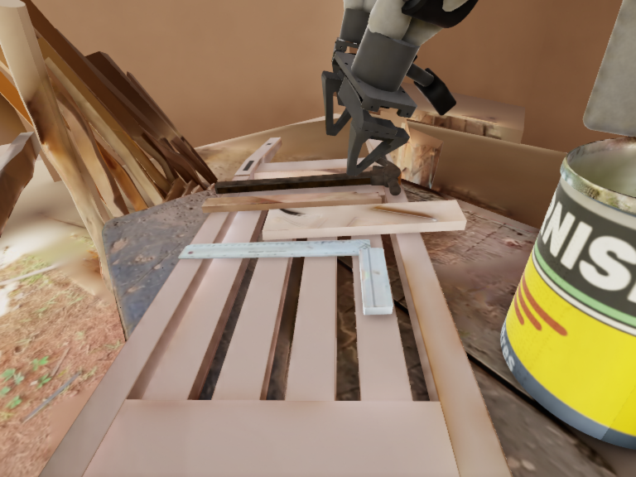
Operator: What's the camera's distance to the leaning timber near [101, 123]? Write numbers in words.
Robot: one hundred fourteen centimetres
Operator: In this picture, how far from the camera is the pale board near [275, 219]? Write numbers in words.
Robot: fifty-three centimetres
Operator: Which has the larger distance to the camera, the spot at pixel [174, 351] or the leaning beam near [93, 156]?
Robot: the leaning beam near [93, 156]
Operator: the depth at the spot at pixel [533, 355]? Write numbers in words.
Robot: thirty centimetres
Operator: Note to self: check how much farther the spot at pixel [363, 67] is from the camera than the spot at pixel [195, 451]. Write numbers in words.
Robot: eight centimetres
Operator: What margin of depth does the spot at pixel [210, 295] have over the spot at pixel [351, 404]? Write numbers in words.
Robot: thirteen centimetres
